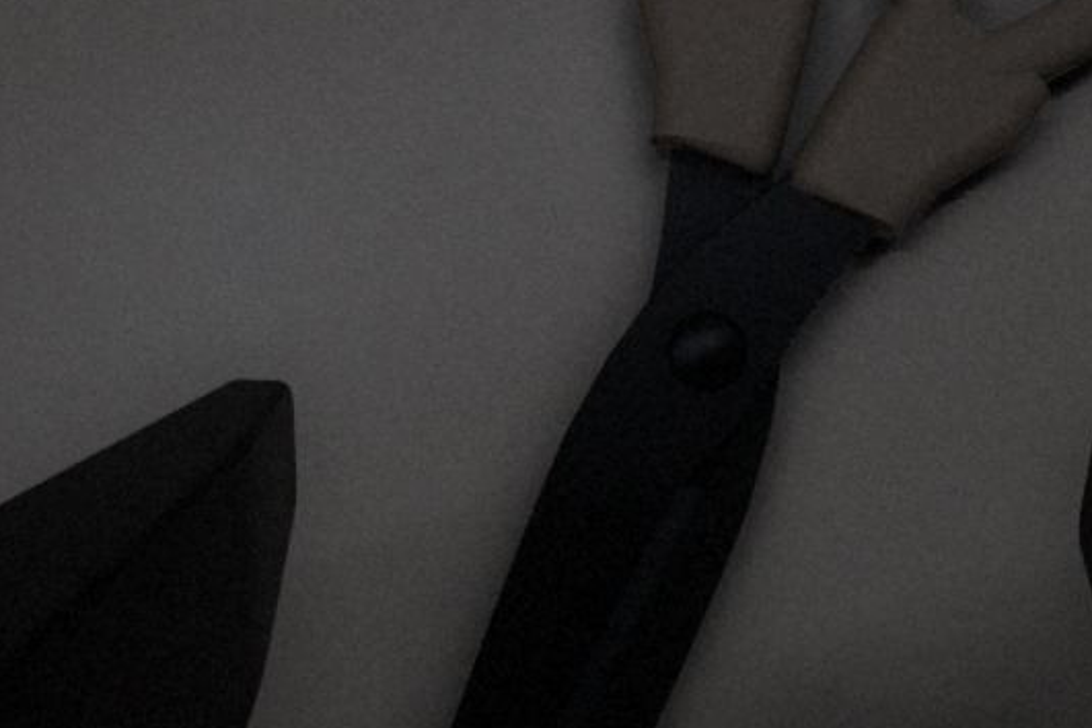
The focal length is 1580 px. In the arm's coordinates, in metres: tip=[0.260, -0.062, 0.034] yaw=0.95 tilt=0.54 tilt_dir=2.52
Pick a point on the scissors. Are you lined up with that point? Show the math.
Scissors: pixel (620, 597)
Going straight down, the gripper lands at: (661, 474)
Gap right in the picture: about -0.003 m
Gap up in the picture: about -0.011 m
Picture right, in the arm's axes = (cos(yaw), sin(yaw)) = (cos(0.95), sin(0.95)) = (0.582, 0.813)
Picture up, in the arm's axes = (-sin(yaw), cos(yaw)) = (-0.813, 0.582)
Move = gap right * picture right + gap up * picture up = -0.003 * (0.582, 0.813) + (-0.011) * (-0.813, 0.582) = (0.007, -0.009) m
Target = tip + move = (0.260, -0.062) + (0.007, -0.009) = (0.267, -0.071) m
Distance to move = sqrt(0.007^2 + (-0.009)^2) = 0.011 m
Lined up (within 0.02 m)? 0.011 < 0.02, so yes
